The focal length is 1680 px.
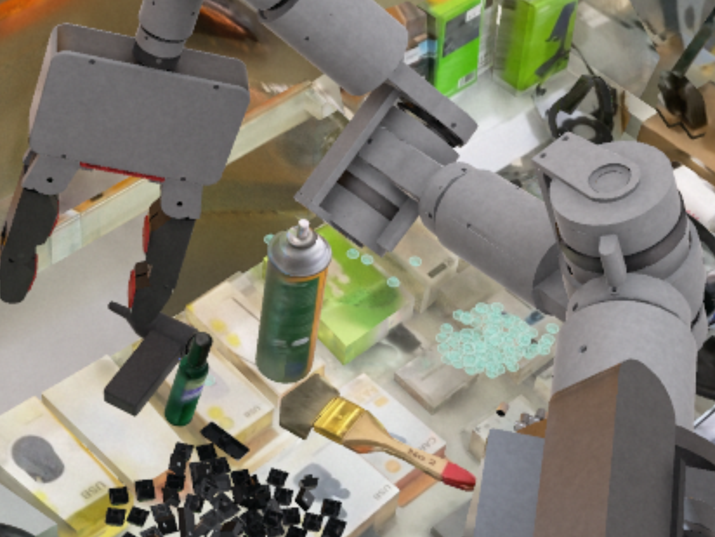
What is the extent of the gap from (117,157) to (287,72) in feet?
2.23

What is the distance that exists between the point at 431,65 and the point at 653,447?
1228 mm

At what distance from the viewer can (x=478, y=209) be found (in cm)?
132.7

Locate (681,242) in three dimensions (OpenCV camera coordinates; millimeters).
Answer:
(219, -18, 1149)

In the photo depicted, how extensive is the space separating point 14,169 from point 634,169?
5.981 ft

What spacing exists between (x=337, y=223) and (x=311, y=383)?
311 mm

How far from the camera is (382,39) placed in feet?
4.50

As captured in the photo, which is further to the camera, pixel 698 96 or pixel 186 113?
pixel 698 96

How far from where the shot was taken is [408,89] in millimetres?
1399

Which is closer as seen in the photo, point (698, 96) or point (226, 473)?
point (226, 473)

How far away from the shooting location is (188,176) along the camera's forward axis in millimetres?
1509

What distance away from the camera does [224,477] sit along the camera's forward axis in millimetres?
1598

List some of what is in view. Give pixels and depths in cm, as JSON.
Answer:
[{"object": "green aerosol can", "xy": [290, 315], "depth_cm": 161.4}, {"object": "black electric blower", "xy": [148, 362], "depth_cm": 166.0}, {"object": "black clamp", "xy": [689, 117], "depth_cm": 189.9}, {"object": "green box", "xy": [535, 30], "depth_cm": 197.0}, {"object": "wooden paintbrush", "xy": [295, 417], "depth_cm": 165.3}]

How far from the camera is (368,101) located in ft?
4.69

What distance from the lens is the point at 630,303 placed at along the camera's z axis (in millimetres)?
1109

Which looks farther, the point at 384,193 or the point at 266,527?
the point at 266,527

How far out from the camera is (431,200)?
136.9 cm

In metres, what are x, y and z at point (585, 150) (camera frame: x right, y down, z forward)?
(0.158, -0.082, 1.169)
